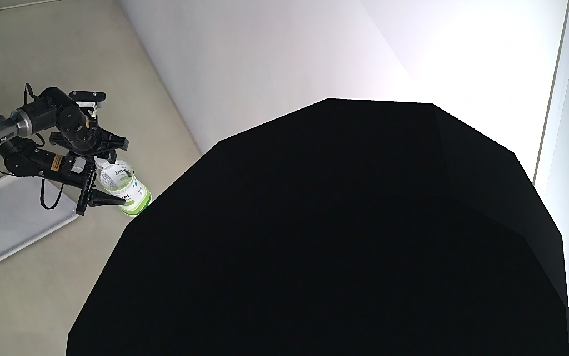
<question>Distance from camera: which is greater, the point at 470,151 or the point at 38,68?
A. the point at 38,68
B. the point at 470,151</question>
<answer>A</answer>
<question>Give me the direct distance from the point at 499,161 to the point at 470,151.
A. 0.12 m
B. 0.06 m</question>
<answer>B</answer>
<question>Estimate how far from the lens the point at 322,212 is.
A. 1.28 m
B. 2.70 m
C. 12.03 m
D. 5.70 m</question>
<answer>B</answer>
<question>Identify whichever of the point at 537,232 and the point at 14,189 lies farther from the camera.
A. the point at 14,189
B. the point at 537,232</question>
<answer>A</answer>
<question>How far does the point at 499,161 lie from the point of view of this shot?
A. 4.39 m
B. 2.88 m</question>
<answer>B</answer>
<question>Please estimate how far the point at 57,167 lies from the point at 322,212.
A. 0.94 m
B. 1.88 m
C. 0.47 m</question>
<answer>B</answer>
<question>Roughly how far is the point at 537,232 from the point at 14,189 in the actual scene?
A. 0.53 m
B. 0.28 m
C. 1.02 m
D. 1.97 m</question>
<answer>D</answer>
